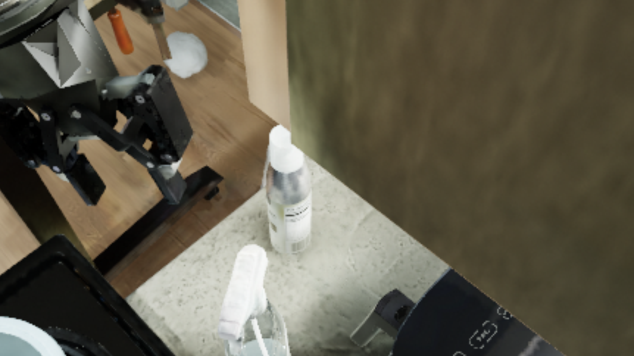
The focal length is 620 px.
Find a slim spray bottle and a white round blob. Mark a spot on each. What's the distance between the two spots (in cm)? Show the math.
Slim spray bottle: at (290, 209), depth ≈ 70.7 cm
White round blob: at (190, 50), depth ≈ 211.3 cm
Offset across the image ≈ 68.2 cm
Depth offset = 211.3 - 70.7 = 140.6 cm
Total distance = √(offset across the image² + depth offset²) = √(68.2² + 140.6²) = 156.3 cm
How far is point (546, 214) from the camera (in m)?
0.099
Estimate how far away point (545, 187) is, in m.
0.095
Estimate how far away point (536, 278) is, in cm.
11.1
